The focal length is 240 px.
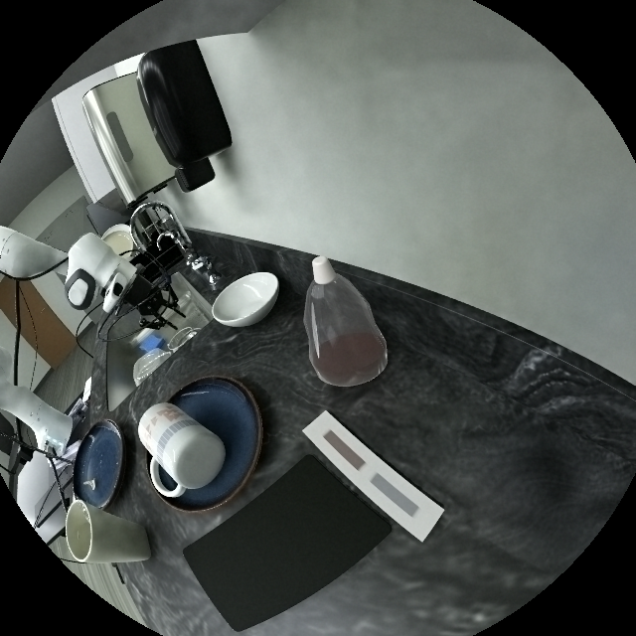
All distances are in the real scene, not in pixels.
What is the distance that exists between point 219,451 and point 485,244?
366 mm

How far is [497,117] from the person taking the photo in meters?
0.094

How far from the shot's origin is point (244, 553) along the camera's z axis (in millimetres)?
176

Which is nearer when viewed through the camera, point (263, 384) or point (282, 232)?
point (263, 384)

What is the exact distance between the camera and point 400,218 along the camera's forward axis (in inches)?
8.93

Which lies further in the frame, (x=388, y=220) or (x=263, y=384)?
(x=263, y=384)

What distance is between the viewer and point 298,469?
0.246m

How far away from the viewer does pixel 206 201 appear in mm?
590

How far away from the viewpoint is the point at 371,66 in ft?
0.401

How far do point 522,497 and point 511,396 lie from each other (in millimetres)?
127

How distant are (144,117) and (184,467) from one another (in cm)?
86.8

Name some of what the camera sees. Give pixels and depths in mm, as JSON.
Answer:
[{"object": "bottle", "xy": [336, 309], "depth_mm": 235}, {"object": "cream mug", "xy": [136, 526], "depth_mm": 186}, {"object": "white bowl", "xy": [246, 295], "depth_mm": 513}, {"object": "white cup", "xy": [176, 437], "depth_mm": 220}, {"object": "black mat", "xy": [251, 551], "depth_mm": 178}, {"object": "dark blue plate", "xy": [92, 462], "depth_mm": 290}]

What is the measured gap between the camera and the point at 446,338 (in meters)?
0.261

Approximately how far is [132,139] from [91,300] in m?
0.473

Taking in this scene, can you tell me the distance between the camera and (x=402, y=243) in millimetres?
248

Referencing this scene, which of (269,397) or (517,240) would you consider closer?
(517,240)

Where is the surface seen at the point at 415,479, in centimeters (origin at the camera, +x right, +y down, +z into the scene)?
(10.5, 17.2, 20.6)

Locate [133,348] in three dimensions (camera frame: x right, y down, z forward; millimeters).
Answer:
(-765, 126, 806)
